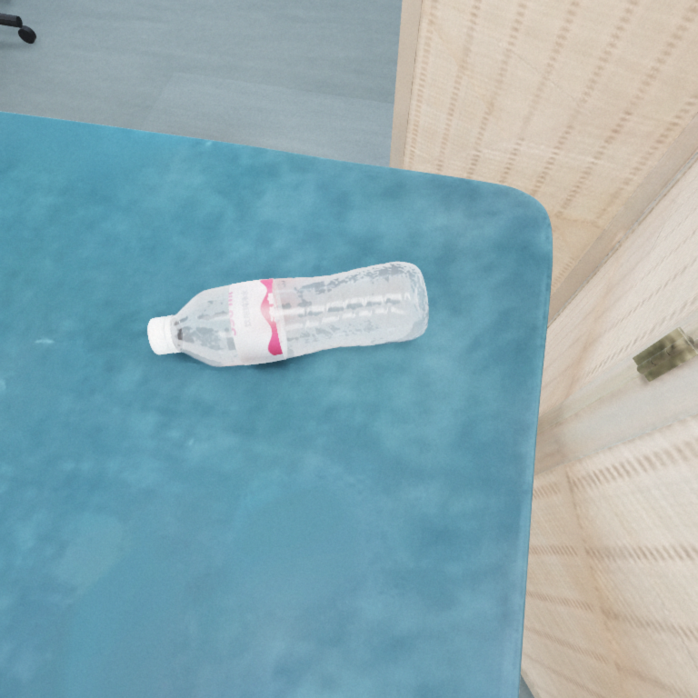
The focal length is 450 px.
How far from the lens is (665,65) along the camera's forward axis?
58.4cm

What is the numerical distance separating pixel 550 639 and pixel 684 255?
0.563 m

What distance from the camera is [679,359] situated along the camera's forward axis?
24.4cm

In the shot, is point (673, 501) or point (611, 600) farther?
point (611, 600)

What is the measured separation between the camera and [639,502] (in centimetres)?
33.8

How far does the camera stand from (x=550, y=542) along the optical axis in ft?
1.662

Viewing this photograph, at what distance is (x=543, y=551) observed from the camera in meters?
0.535

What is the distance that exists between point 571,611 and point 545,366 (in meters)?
0.316

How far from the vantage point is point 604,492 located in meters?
0.373

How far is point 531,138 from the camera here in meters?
0.757

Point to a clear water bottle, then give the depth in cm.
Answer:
(369, 301), 34.2 cm

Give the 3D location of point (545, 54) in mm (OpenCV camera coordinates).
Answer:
(285, -426, 650)

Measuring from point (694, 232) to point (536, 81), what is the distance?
16.78 inches

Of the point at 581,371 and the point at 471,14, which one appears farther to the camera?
the point at 471,14

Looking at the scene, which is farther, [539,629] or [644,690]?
[539,629]

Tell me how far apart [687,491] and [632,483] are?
0.048 m

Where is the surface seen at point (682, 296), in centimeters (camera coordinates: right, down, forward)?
(23.3, -3.6, 31.3)

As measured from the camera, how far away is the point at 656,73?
23.43 inches
